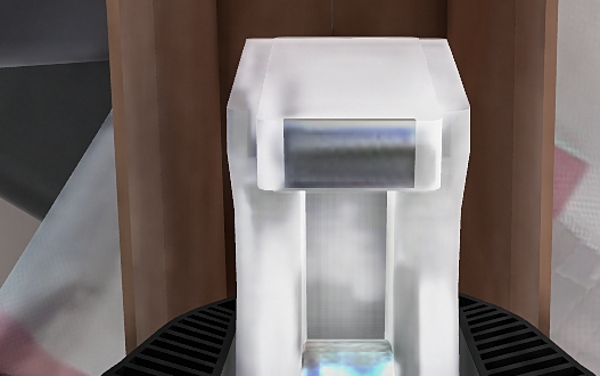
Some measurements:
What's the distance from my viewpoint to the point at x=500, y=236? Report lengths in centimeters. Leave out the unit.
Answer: 24.9
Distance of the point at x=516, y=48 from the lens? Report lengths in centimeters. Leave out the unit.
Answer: 22.1
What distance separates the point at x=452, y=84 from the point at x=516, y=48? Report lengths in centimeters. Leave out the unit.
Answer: 7.6
